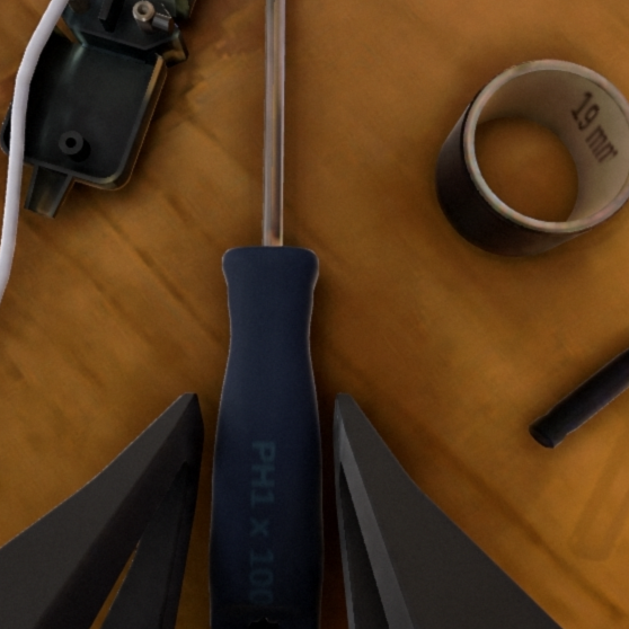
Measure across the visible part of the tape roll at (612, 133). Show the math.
Real span ~ 4.2 cm
Edges: (495, 75), (575, 236)
Apparent span = sqrt((575 - 495)**2 + (236 - 75)**2) = 180 px
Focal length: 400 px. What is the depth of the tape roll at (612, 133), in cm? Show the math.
Depth = focal length * real span / apparent span = 400 * 4.2 / 180 = 9.3 cm
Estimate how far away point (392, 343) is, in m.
0.11
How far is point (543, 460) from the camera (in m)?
0.10
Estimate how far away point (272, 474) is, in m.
0.08
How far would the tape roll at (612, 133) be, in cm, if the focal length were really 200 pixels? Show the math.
Depth = focal length * real span / apparent span = 200 * 4.2 / 180 = 4.7 cm
